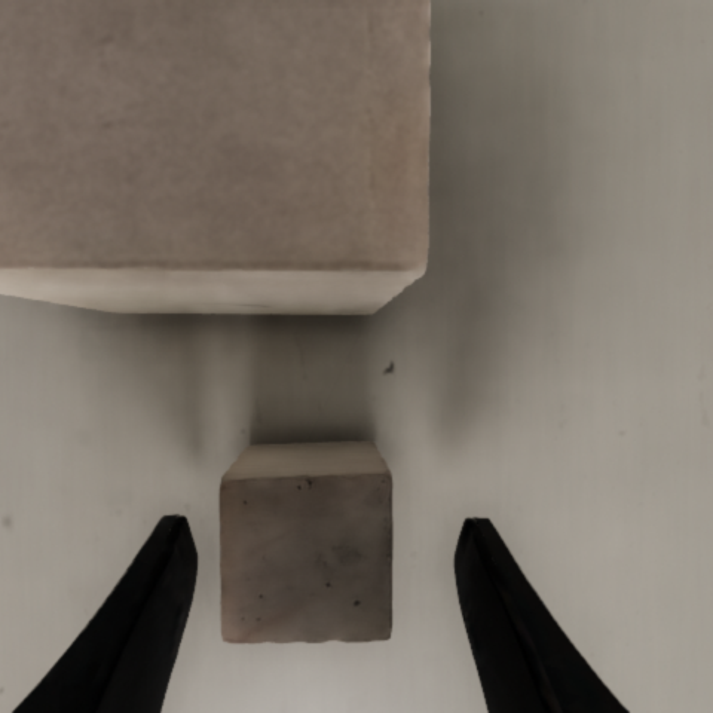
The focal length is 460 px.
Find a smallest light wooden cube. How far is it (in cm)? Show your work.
Location: (291, 578)
Endpoints: (306, 442), (306, 643)
Size in the image = 643 - 442 = 201 px
True size: about 5.0 cm
Distance from the camera = focal length * true size / size in the image = 460 * 5.0 / 201 = 11.4 cm
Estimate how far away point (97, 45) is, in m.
0.06
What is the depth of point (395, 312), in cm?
14.4
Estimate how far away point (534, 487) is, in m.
0.15
